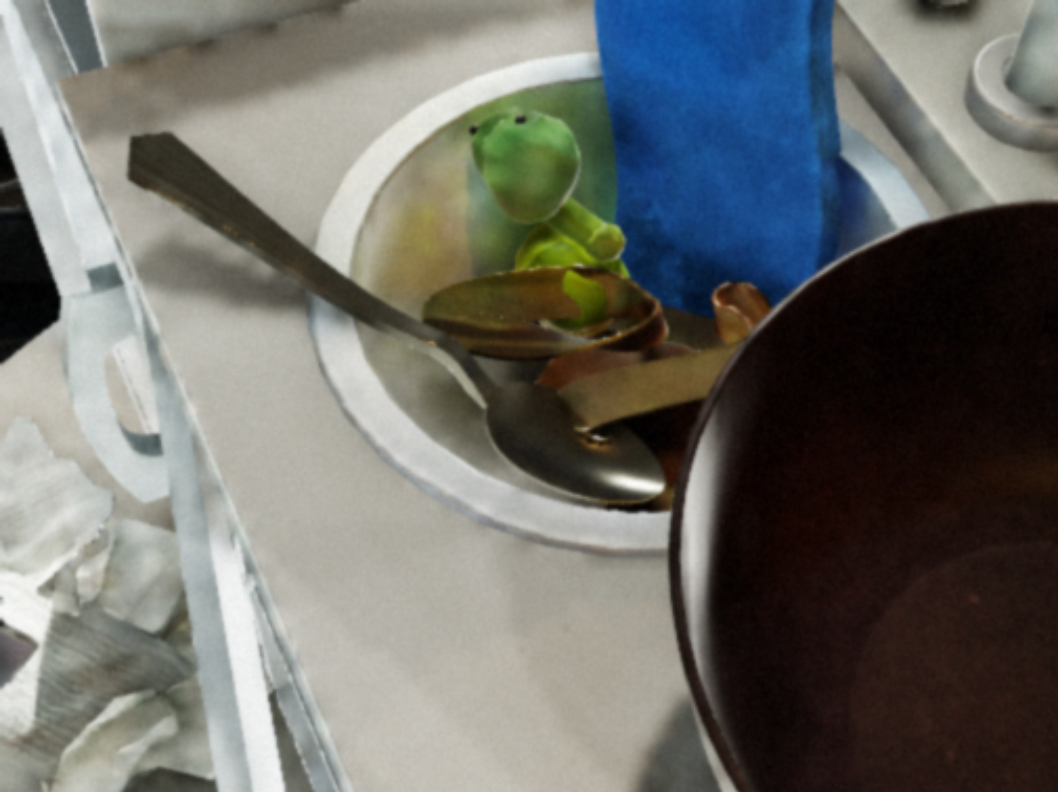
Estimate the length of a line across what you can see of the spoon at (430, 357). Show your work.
Physical size: about 14.8 cm
Endpoints: (127, 162), (649, 498)
Size in the image = sqrt((649 - 127)^2 + (498 - 162)^2) = 621 px
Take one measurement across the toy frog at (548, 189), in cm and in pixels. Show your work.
Physical size: about 2.2 cm
Endpoints: (505, 212), (577, 175)
Size in the image = sqrt((577 - 505)^2 + (212 - 175)^2) = 81 px
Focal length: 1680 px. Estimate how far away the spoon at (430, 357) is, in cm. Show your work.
Depth = focal length * physical size / size in the image = 1680 * 14.8 / 621 = 40.0 cm
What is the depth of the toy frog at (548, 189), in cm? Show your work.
Depth = focal length * physical size / size in the image = 1680 * 2.2 / 81 = 45.6 cm
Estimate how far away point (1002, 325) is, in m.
0.34
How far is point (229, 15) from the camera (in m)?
0.46
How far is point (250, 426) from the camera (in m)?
0.40
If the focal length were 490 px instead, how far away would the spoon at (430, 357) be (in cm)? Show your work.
Depth = focal length * physical size / size in the image = 490 * 14.8 / 621 = 11.7 cm
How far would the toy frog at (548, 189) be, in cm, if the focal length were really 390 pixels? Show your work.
Depth = focal length * physical size / size in the image = 390 * 2.2 / 81 = 10.6 cm
